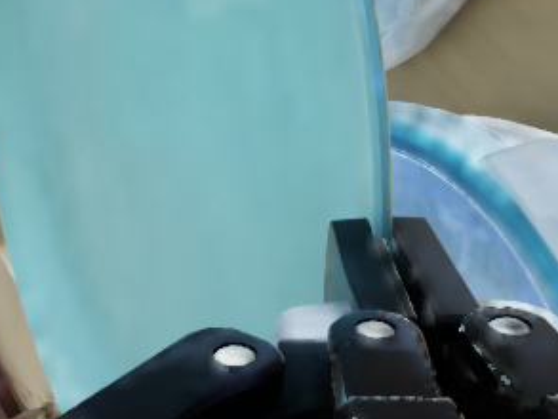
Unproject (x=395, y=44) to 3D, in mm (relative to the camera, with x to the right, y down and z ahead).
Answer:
(41, -59, 368)

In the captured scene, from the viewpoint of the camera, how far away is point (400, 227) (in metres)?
0.16

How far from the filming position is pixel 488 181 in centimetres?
24.9

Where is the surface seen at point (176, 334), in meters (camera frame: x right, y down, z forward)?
(-0.029, 0.036, 0.282)

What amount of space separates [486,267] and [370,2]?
0.13 meters

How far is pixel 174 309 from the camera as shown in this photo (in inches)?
11.04

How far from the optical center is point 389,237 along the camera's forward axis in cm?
16.0

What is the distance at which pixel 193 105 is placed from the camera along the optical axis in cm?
24.6

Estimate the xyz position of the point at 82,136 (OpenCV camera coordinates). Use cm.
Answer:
(-6.5, -2.4, 32.4)

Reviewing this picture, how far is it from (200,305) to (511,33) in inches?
5.73

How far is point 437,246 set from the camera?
0.516 ft

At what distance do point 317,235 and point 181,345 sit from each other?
8.3 cm

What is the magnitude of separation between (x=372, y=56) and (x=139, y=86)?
0.13m

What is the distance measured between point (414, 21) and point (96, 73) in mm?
117

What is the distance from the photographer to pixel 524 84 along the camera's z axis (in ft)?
1.10

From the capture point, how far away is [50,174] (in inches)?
14.09

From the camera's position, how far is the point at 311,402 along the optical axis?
0.12m

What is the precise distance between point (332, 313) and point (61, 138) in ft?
0.73
